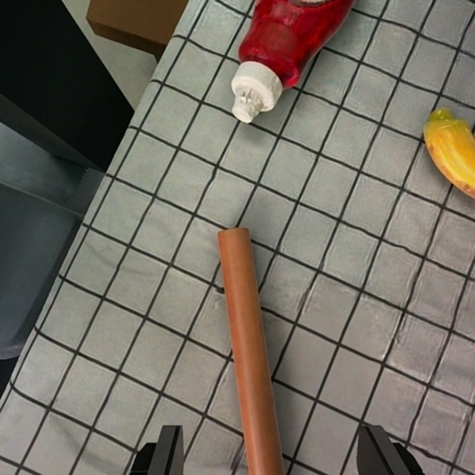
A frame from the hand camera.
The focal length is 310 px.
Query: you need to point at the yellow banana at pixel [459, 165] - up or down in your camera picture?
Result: up
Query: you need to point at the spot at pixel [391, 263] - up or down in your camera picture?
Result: up
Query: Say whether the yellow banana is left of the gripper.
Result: nope
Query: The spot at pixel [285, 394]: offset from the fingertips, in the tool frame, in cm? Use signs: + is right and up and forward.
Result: [2.6, -7.2, 11.7]
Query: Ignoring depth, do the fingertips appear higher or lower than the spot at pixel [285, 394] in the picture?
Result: lower
